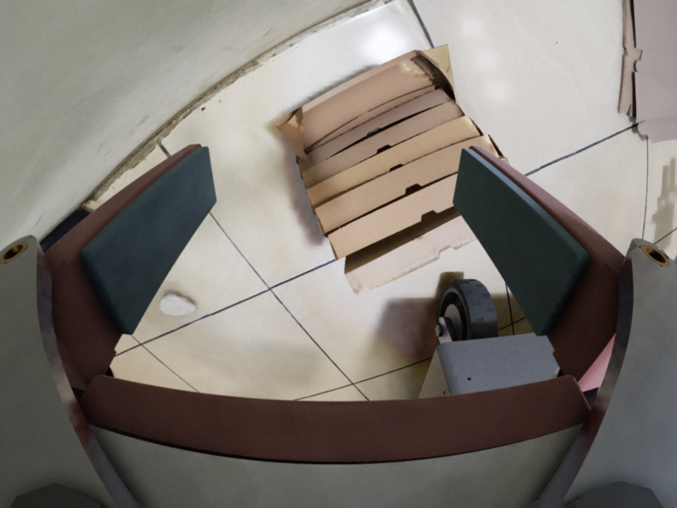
Along the viewing direction, how far away is the spot at pixel (x=291, y=366) in inches?

27.0

For this image, determine the depth of the cardboard box @ (x=358, y=201). (Unit: inches)

11.1

How distant is the spot at pixel (x=164, y=7) from the spot at pixel (x=284, y=186) in inches?

14.5

How far does the camera sit from the spot at pixel (x=205, y=144) in inches?

16.3

Farther one, the spot at pixel (x=164, y=7) or the spot at pixel (x=284, y=186)?

spot at pixel (x=284, y=186)

